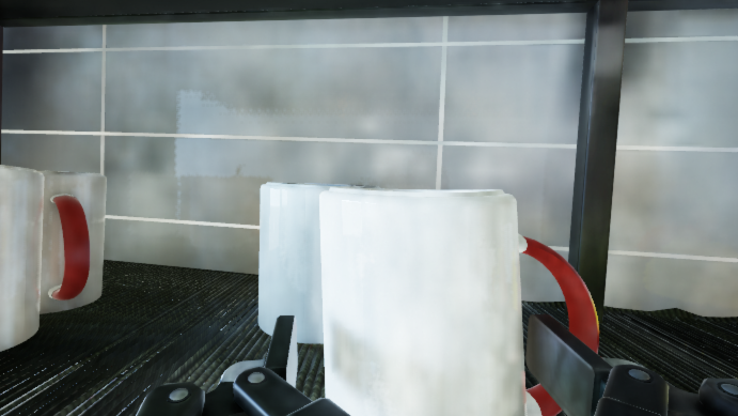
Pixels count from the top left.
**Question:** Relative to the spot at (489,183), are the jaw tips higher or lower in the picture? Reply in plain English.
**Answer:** In the picture, the jaw tips appear lower than the spot at (489,183).

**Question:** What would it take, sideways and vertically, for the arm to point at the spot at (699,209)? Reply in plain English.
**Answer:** Move 32.4 centimeters to the right and 0.1 centimeters up.

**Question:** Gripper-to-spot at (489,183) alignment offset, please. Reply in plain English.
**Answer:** Move the gripper 13.8 centimeters to the right and 2.1 centimeters up.

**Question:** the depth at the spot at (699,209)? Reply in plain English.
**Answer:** The depth is 39.1 centimeters.

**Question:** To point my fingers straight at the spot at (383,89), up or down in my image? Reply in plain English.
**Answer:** Up, in the camera frame.

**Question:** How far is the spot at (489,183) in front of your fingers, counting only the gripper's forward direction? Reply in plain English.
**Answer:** The spot at (489,183): 26.7 centimeters.

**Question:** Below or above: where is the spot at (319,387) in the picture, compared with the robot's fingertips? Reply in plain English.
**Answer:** In the picture, the spot at (319,387) is below the robot's fingertips.

